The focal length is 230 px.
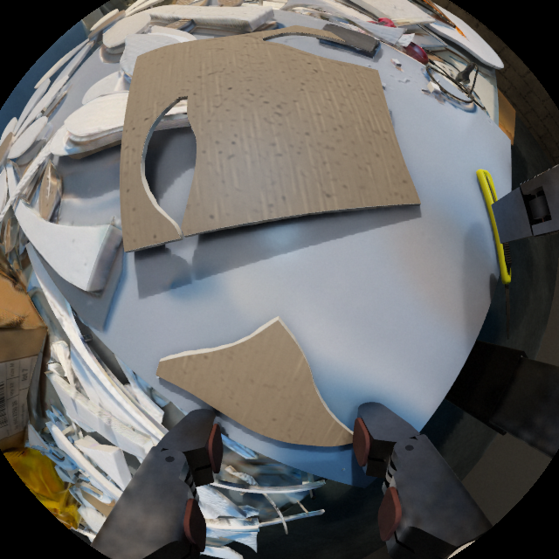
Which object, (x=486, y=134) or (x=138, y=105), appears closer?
(x=138, y=105)

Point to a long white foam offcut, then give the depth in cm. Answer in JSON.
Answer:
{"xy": [104, 425], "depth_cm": 14.7}

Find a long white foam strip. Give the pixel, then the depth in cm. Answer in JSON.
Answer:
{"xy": [67, 320], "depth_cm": 16.1}

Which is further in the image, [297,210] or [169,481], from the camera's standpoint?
[297,210]

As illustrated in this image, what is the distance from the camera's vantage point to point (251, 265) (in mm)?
150

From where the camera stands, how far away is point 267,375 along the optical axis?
14.1cm

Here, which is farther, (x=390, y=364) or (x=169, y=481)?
(x=390, y=364)

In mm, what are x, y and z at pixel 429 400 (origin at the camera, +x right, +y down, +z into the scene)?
(129, 104, 144)

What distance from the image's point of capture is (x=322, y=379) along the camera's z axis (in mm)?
146

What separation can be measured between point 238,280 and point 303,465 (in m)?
0.161

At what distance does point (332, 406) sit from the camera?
14.5 cm

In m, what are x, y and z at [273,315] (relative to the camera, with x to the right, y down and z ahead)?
(-0.004, 0.024, 0.148)

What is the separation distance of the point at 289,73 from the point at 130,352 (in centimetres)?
26.2

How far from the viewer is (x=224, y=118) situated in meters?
0.131

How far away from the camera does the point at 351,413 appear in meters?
0.144

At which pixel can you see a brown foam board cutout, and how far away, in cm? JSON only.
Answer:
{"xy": [286, 164], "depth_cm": 13.7}

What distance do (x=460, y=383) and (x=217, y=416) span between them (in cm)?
44.2

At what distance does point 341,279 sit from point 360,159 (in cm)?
8.9

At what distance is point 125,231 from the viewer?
133mm

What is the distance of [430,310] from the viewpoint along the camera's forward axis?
147 millimetres
